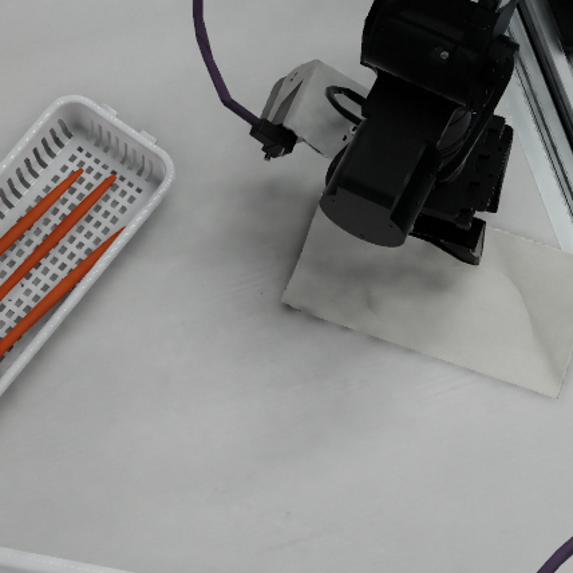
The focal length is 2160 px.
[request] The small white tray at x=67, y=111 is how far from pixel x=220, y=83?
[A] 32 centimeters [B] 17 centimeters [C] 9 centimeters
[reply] B
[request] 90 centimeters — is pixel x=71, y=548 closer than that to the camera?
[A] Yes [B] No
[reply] B
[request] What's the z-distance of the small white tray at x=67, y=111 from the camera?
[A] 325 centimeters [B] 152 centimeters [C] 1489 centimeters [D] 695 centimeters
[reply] B
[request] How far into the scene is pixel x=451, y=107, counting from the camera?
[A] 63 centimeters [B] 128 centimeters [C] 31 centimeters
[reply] B
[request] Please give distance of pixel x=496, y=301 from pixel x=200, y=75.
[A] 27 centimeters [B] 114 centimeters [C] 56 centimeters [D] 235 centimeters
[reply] A
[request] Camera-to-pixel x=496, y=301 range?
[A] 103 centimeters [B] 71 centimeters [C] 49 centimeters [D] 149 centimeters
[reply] D
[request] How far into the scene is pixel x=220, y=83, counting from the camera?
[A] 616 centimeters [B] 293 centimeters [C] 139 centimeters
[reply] C
